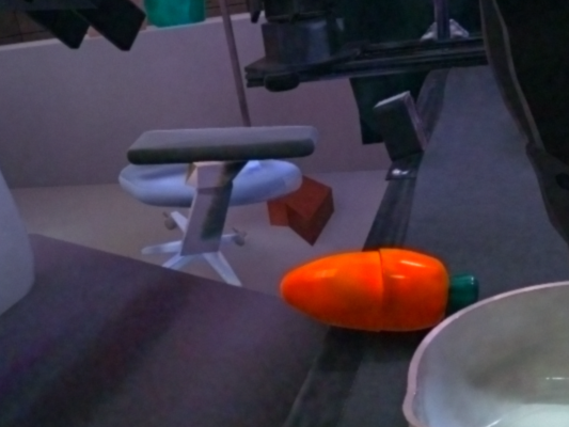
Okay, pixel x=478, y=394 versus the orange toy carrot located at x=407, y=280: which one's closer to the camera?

pixel x=478, y=394

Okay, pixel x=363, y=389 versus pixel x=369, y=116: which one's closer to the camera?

pixel x=363, y=389

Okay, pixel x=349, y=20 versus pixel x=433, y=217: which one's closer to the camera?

pixel x=433, y=217

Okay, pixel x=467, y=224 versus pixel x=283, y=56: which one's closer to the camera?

pixel x=467, y=224

